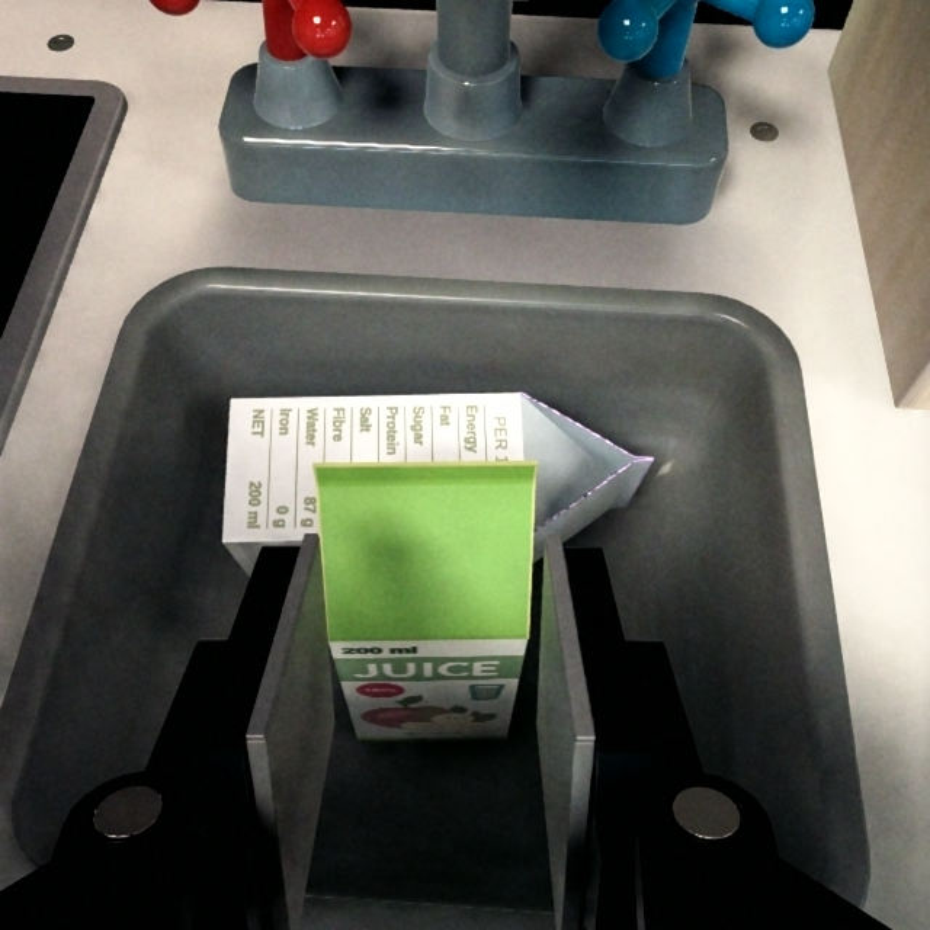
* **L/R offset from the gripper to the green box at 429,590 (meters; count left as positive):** +0.002
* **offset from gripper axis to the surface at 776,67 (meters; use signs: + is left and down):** (-0.097, -0.059)
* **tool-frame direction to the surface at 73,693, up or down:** down
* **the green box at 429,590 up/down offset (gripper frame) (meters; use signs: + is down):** +0.014
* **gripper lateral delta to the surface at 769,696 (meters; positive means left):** -0.069
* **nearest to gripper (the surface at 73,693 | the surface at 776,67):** surface at 73,693
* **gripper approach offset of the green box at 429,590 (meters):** 0.031
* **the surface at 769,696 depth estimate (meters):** 0.201
